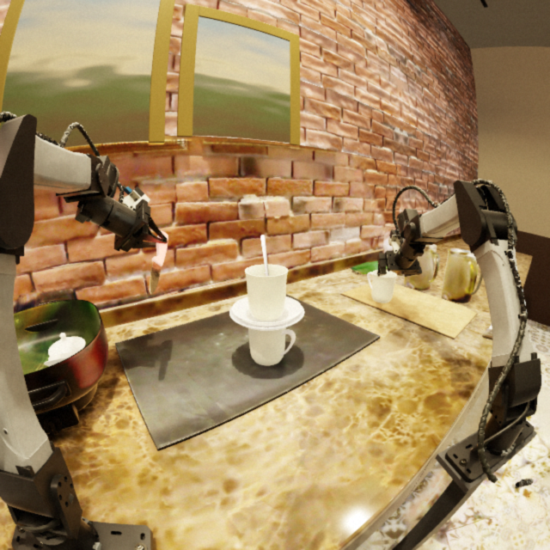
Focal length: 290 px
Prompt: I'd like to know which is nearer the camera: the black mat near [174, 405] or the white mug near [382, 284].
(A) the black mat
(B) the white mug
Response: (A)

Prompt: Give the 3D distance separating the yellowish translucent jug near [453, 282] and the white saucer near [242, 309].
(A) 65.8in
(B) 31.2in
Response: (B)

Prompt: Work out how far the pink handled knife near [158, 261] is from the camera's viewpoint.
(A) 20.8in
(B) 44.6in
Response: (A)

